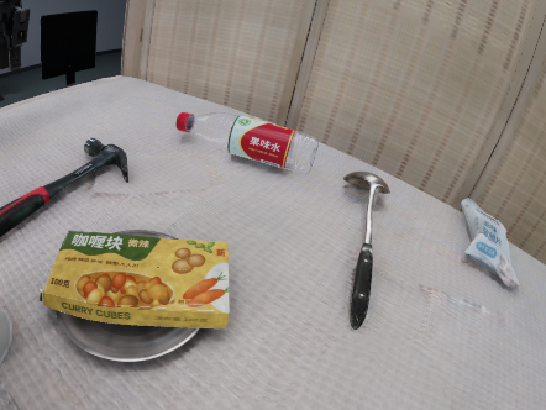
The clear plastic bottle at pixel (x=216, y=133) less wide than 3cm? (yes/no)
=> No.
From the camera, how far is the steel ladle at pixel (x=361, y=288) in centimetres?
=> 27.9
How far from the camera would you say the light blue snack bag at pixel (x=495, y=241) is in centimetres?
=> 39.3
